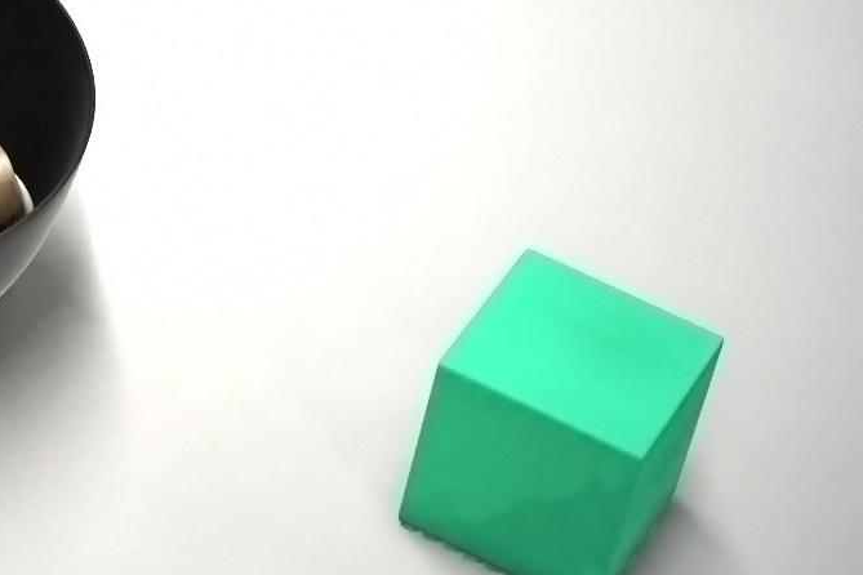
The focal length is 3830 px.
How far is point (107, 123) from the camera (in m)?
1.048
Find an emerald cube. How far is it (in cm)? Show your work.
Pixel: (546, 454)
Endpoints: (492, 565), (619, 290)
Size in pixels = √((619 − 492)² + (565 − 290)²) = 303 px
Physical size ≈ 7.4 cm
Distance = focal length × physical size ÷ size in pixels = 3830 × 7.4 ÷ 303 = 93.5 cm
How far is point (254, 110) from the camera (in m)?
1.061
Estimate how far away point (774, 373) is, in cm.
100.1
